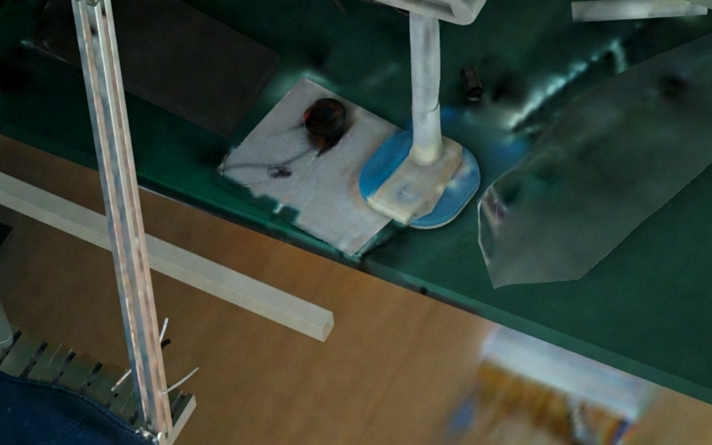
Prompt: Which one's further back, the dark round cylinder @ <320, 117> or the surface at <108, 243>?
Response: The surface at <108, 243>.

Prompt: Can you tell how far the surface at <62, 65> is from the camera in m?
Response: 3.77 m.

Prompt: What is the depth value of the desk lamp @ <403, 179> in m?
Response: 3.58 m.

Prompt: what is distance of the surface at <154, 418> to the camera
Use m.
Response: 3.33 m.

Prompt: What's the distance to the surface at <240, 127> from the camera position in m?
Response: 3.68 m.

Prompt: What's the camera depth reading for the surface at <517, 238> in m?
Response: 3.49 m.

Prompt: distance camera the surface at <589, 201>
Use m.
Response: 3.53 m.

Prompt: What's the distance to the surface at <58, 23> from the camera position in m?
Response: 3.78 m.

